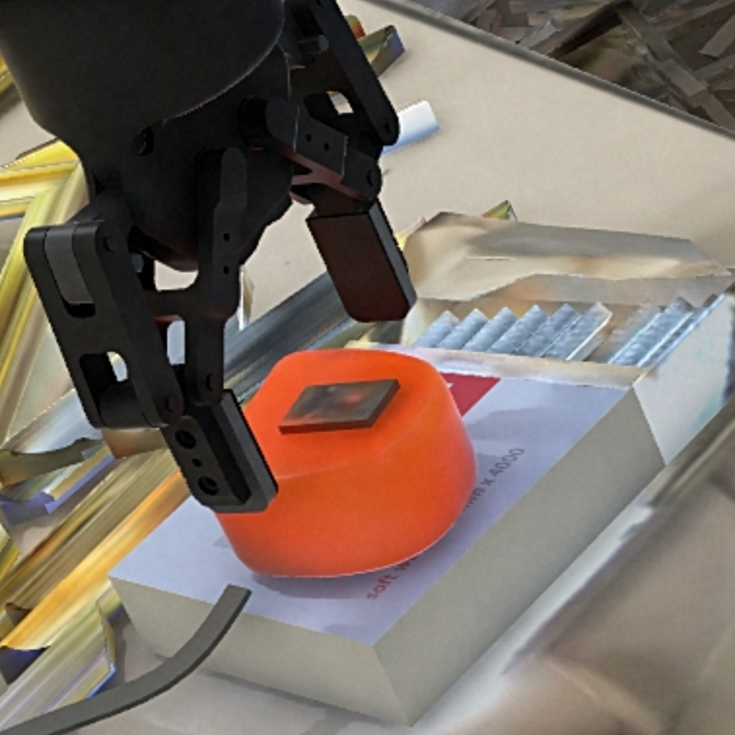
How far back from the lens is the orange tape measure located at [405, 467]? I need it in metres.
0.885 m
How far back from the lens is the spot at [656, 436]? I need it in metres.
0.943 m
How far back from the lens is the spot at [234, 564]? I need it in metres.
0.935 m
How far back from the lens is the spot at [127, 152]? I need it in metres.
0.832 m
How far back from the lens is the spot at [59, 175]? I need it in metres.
1.241 m
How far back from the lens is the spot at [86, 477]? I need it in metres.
1.078 m
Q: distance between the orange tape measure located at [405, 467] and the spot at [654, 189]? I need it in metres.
0.246 m
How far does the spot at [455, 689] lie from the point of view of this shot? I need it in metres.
0.894 m
